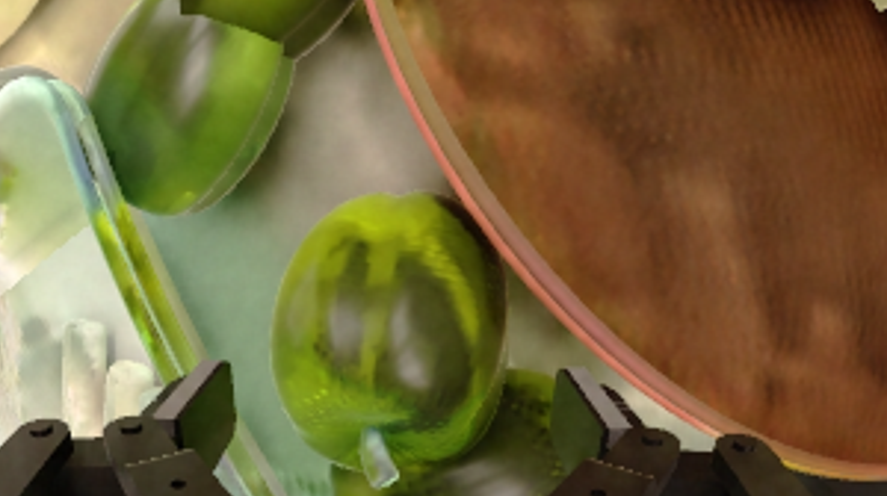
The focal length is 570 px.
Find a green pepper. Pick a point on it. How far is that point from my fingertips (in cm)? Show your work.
Where the fingertips would meet: at (393, 391), depth ≈ 14.9 cm
Green pepper: at (376, 349), depth ≈ 15.4 cm
Forward = object depth - fingertip depth = 15.4 - 14.9 = 0.5 cm
Right of the fingertips ≈ -0.5 cm
Down from the fingertips ≈ -1.1 cm
Straight-line distance = √(forward² + right² + down²) = √(0.5² + (-0.5)² + (-1.1)²) = 1.3 cm
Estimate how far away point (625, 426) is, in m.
0.11
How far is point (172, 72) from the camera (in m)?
0.18
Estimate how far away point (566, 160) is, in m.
0.17
